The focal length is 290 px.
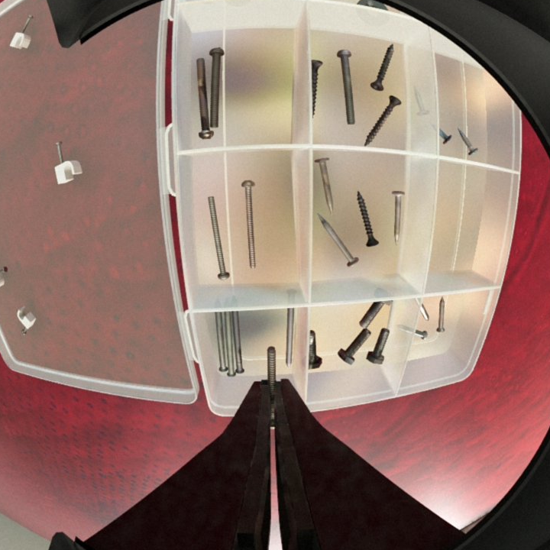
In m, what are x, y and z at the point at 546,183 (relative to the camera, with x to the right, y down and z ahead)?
(0.183, -0.061, 0.123)

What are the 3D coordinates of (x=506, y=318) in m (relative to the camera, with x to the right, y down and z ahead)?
(0.168, 0.033, 0.159)

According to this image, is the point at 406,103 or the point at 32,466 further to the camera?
the point at 32,466

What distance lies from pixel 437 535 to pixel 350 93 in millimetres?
134

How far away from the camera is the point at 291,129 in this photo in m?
0.107

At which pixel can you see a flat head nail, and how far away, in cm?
(329, 198), 11.6 cm

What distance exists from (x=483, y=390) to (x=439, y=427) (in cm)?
5.0

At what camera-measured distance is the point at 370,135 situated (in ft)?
0.352

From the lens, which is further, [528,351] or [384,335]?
[528,351]

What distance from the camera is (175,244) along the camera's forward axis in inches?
4.91

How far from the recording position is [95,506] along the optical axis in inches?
9.30

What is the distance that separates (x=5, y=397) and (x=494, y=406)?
18.12 inches

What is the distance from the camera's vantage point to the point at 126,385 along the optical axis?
14.1cm

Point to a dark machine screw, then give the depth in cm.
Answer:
(203, 105), 9.7 cm

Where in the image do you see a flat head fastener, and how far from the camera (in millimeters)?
[351, 263], 126 millimeters

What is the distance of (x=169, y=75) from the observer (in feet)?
0.316

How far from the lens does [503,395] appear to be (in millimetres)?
195

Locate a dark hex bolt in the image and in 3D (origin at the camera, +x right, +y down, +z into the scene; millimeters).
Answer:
(375, 358), at (54, 45, 142)

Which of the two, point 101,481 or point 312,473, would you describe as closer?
point 312,473

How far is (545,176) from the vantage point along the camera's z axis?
121 millimetres

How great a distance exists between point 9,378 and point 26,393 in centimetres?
1.9
